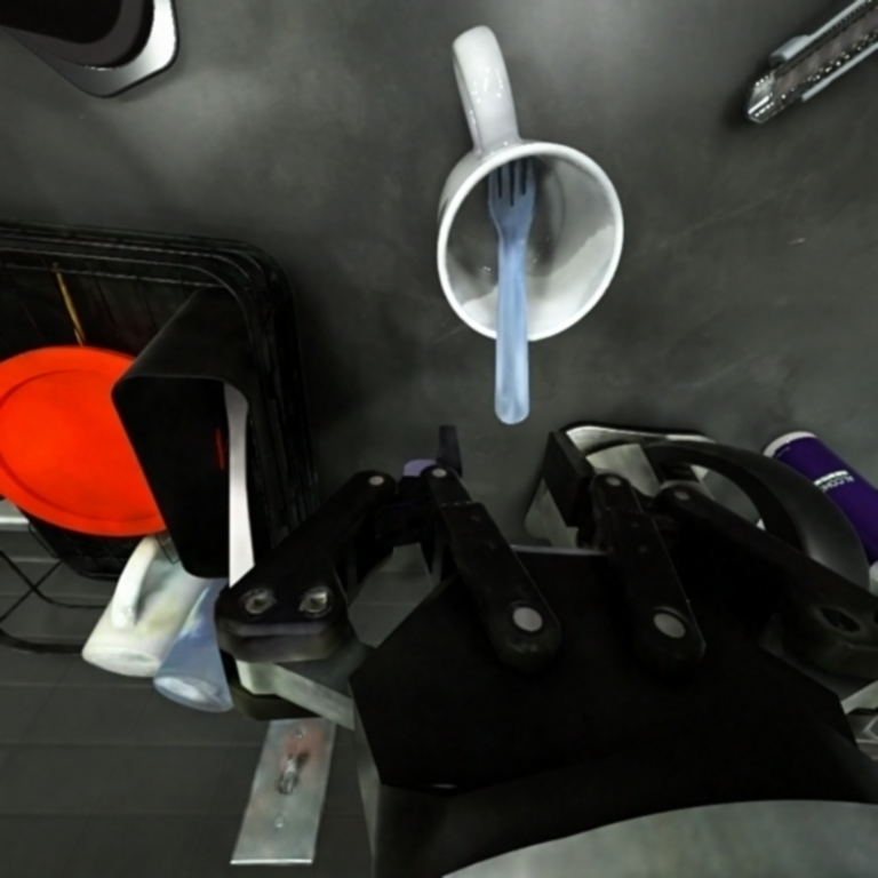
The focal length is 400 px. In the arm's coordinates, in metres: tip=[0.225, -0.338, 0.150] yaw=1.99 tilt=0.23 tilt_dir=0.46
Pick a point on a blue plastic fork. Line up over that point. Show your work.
Blue plastic fork: at (512, 329)
Where the gripper would land: (469, 298)
Offset right in the picture ≈ 0.013 m
Offset up in the picture ≈ 0.020 m (measured in the arm's xy plane; from this camera angle, the point appears below the landing spot)
Picture right, in the arm's axes = (cos(yaw), sin(yaw)) = (cos(1.99), sin(1.99)) = (-0.407, 0.913)
Picture up, in the arm's axes = (-sin(yaw), cos(yaw)) = (-0.913, -0.407)
Move = offset right × picture right + offset up × picture up = 0.013 × (-0.407, 0.913) + 0.020 × (-0.913, -0.407) = (-0.024, 0.004) m
New position = tip + move = (0.225, -0.338) + (-0.024, 0.004) = (0.201, -0.334) m
Distance to move = √((-0.024)² + 0.004²) = 0.024 m
Lined up before moving (within 0.02 m)? 0.024 ≥ 0.02, so no
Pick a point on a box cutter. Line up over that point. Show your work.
Box cutter: at (788, 77)
Where the gripper would land: (469, 298)
Offset right in the picture ≈ 0.156 m
Offset up in the picture ≈ 0.137 m
Picture right, in the arm's axes = (cos(yaw), sin(yaw)) = (cos(1.99), sin(1.99)) = (-0.407, 0.913)
Picture up, in the arm's axes = (-sin(yaw), cos(yaw)) = (-0.913, -0.407)
Move = offset right × picture right + offset up × picture up = 0.156 × (-0.407, 0.913) + 0.137 × (-0.913, -0.407) = (-0.189, 0.087) m
New position = tip + move = (0.225, -0.338) + (-0.189, 0.087) = (0.036, -0.251) m
Distance to move = √((-0.189)² + 0.087²) = 0.208 m
Lined up before moving (within 0.02 m)? 0.208 ≥ 0.02, so no
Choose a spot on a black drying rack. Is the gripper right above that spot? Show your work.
Black drying rack: at (240, 296)
Where the gripper would land: (469, 298)
Offset right in the picture ≈ -0.117 m
Offset up in the picture ≈ 0.037 m
Picture right, in the arm's axes = (cos(yaw), sin(yaw)) = (cos(1.99), sin(1.99)) = (-0.407, 0.913)
Picture up, in the arm's axes = (-sin(yaw), cos(yaw)) = (-0.913, -0.407)
Move = offset right × picture right + offset up × picture up = -0.117 × (-0.407, 0.913) + 0.037 × (-0.913, -0.407) = (0.014, -0.122) m
New position = tip + move = (0.225, -0.338) + (0.014, -0.122) = (0.239, -0.460) m
Distance to move = √(0.014² + (-0.122)²) = 0.123 m
Lined up (within 0.02 m)? 0.123 ≥ 0.02, so no
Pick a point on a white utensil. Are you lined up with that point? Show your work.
White utensil: at (240, 556)
Where the gripper would land: (469, 298)
Offset right in the picture ≈ -0.141 m
Offset up in the picture ≈ -0.116 m
Picture right, in the arm's axes = (cos(yaw), sin(yaw)) = (cos(1.99), sin(1.99)) = (-0.407, 0.913)
Picture up, in the arm's axes = (-sin(yaw), cos(yaw)) = (-0.913, -0.407)
Move = offset right × picture right + offset up × picture up = -0.141 × (-0.407, 0.913) + (-0.116) × (-0.913, -0.407) = (0.163, -0.082) m
New position = tip + move = (0.225, -0.338) + (0.163, -0.082) = (0.388, -0.420) m
Distance to move = √(0.163² + (-0.082)²) = 0.182 m
Lined up (within 0.02 m)? 0.182 ≥ 0.02, so no
